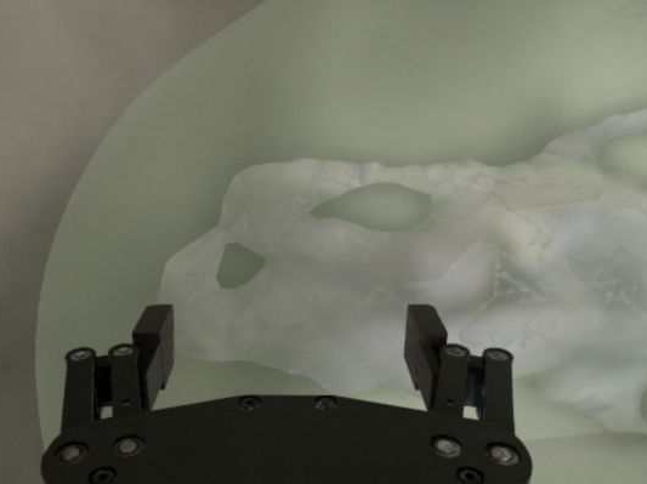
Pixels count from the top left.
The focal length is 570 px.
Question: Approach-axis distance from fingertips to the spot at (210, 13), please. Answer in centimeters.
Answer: Around 2.6 centimeters forward.

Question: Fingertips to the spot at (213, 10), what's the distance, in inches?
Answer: 3.9 inches, roughly.

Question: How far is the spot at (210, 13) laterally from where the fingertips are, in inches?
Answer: 0.9 inches left.

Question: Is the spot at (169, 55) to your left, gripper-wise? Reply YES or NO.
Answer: YES.

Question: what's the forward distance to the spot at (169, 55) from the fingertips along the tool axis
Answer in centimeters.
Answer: I'd say 2.3 centimeters.

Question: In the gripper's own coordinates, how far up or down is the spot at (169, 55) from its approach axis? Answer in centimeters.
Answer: The gripper should go 8.0 centimeters up.

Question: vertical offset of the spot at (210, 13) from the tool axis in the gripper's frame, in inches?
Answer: The gripper should go 3.6 inches up.

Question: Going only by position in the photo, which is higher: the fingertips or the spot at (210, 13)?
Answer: The spot at (210, 13) is higher in the photo.

